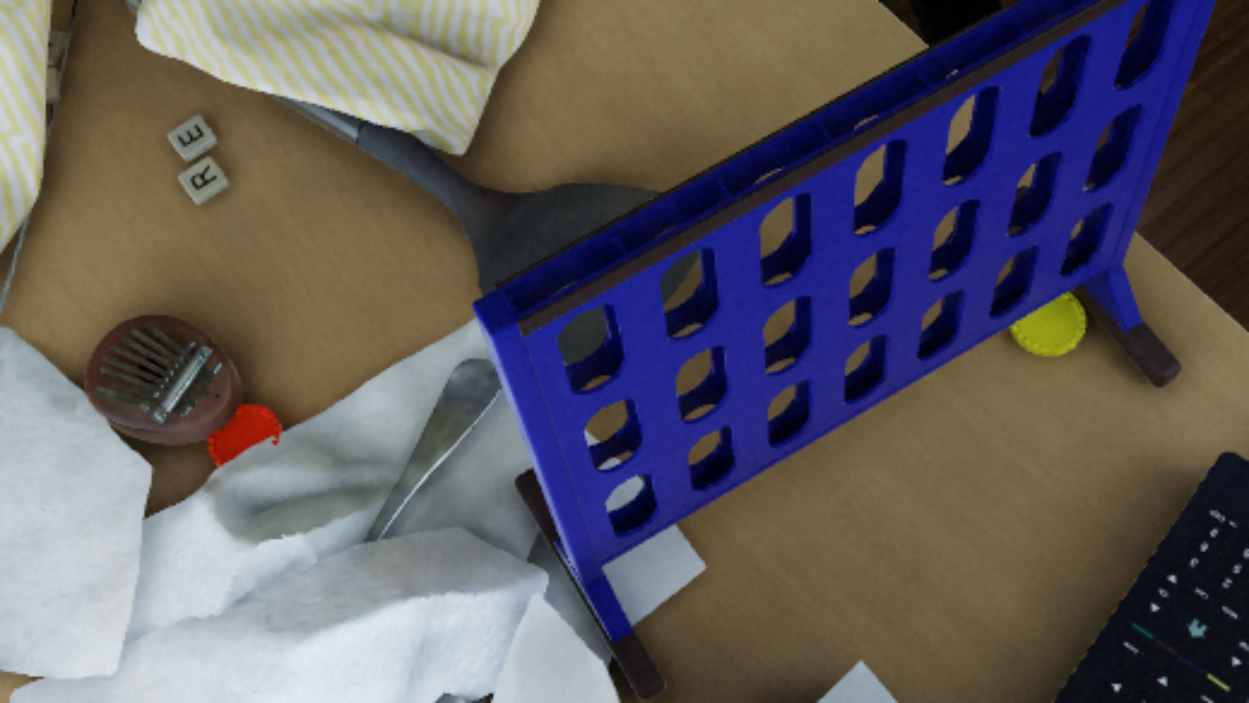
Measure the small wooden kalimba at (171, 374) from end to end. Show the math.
True size ~ 5.5 cm
Edge pixels: (117, 428), (209, 337)
Apparent size = sqrt((209 - 117)**2 + (428 - 337)**2) = 129 px
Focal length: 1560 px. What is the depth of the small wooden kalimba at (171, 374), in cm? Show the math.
Depth = focal length * true size / apparent size = 1560 * 5.5 / 129 = 66.5 cm
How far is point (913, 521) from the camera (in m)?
0.646
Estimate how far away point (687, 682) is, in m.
0.623
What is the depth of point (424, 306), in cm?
71.3
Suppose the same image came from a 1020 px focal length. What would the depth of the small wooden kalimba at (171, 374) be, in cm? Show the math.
Depth = focal length * true size / apparent size = 1020 * 5.5 / 129 = 43.5 cm
